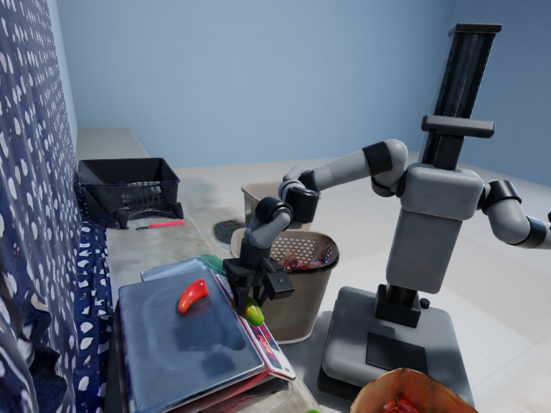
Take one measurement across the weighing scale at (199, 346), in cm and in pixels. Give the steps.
Actual size ≈ 23.1 cm
Edge pixels: (124, 353), (245, 328)
Size in pixels = √((245 - 124)² + (353 - 328)²) = 124 px
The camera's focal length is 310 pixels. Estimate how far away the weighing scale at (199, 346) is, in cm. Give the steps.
Depth = focal length × actual size / size in pixels = 310 × 23.1 / 124 = 57.8 cm
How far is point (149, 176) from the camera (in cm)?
159.4
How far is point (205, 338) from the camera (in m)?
0.629
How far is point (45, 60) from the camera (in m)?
0.919
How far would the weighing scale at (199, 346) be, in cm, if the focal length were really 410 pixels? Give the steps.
Depth = focal length × actual size / size in pixels = 410 × 23.1 / 124 = 76.4 cm
